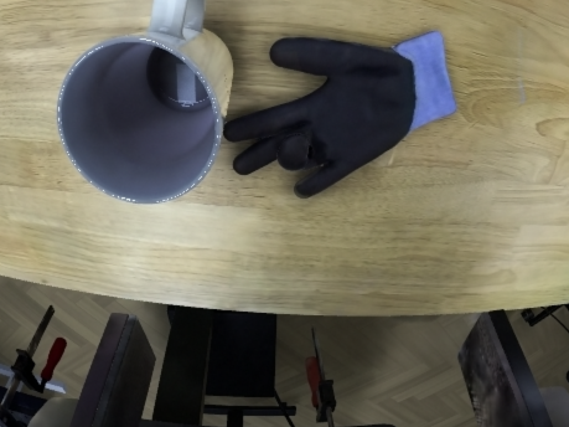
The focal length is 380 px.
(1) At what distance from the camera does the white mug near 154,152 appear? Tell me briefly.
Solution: Roughly 22.2 cm.
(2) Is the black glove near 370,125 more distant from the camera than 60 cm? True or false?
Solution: False
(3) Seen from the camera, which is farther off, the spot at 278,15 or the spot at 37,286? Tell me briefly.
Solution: The spot at 37,286, by depth.
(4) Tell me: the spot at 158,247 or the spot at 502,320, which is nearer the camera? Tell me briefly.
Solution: The spot at 502,320.
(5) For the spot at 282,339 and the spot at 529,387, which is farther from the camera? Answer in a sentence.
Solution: It's the spot at 282,339.
